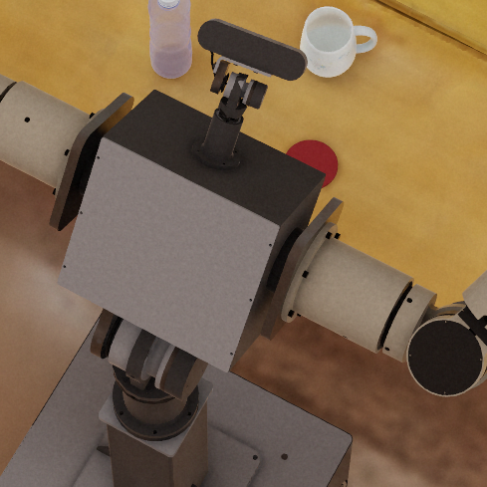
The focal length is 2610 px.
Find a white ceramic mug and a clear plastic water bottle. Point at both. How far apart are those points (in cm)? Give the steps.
White ceramic mug: pixel (321, 33), depth ≈ 433.6 cm
Clear plastic water bottle: pixel (166, 31), depth ≈ 417.6 cm
Difference across the image ≈ 25.7 cm
Depth difference = 433.6 − 417.6 = 16.0 cm
Straight-line distance = √(difference across the image² + depth difference²) = √(25.7² + 16.0²) = 30.3 cm
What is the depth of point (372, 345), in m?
3.65
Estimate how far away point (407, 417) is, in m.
4.80
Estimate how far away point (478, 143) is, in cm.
425.2
